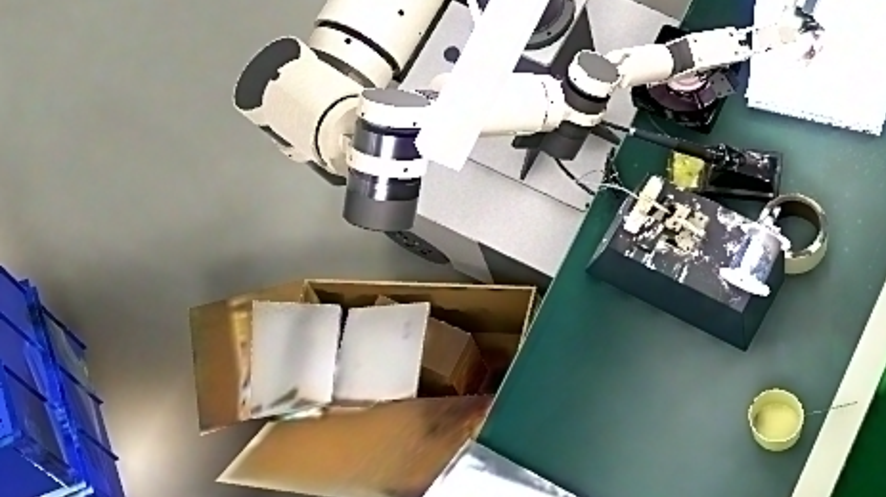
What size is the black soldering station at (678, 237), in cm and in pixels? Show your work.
True span ≈ 24.0 cm
Endpoints: (620, 208), (780, 288)
Span in pixels = √((780 − 620)² + (288 − 208)²) = 179 px
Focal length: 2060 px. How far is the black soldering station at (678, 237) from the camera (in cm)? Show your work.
Distance = focal length × true span ÷ span in pixels = 2060 × 24.0 ÷ 179 = 276.2 cm
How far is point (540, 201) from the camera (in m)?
3.34
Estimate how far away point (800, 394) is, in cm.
270.7
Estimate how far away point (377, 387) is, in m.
3.29
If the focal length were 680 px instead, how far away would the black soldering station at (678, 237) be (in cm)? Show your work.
Distance = focal length × true span ÷ span in pixels = 680 × 24.0 ÷ 179 = 91.2 cm
